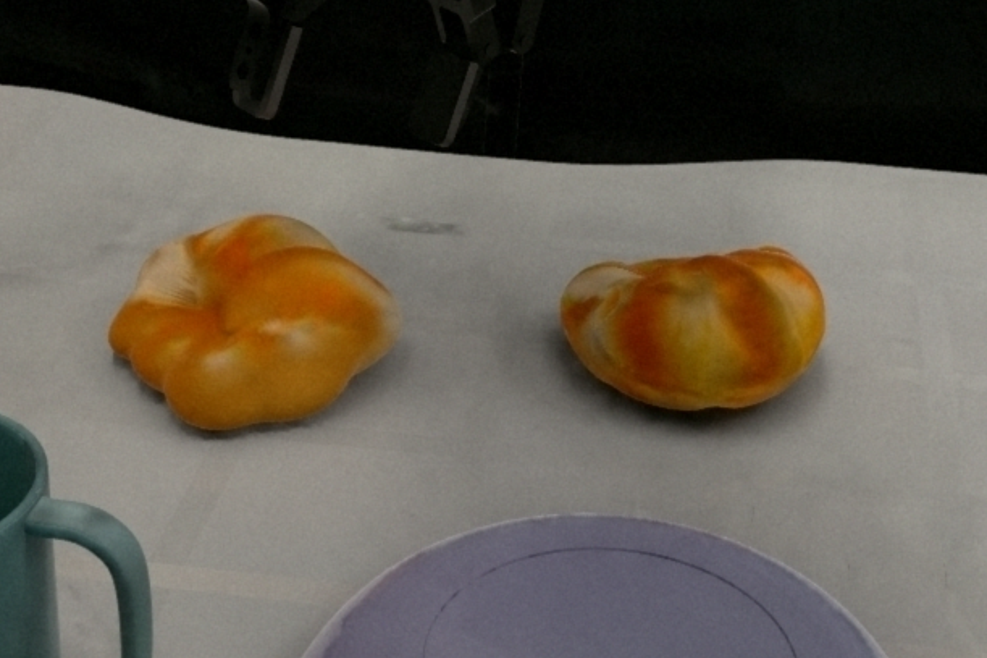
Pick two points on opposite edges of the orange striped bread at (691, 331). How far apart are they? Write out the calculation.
Actual size ≈ 10.2 cm
Edge pixels: (571, 344), (825, 318)
Size in pixels = √((825 − 571)² + (344 − 318)²) = 255 px
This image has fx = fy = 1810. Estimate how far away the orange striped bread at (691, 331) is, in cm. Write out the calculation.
Distance from the camera = focal length × actual size ÷ size in pixels = 1810 × 10.2 ÷ 255 = 72.4 cm
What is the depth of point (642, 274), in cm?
75.5
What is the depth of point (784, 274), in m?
0.717
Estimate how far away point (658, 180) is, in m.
0.908
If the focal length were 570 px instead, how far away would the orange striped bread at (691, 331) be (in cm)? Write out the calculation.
Distance from the camera = focal length × actual size ÷ size in pixels = 570 × 10.2 ÷ 255 = 22.8 cm
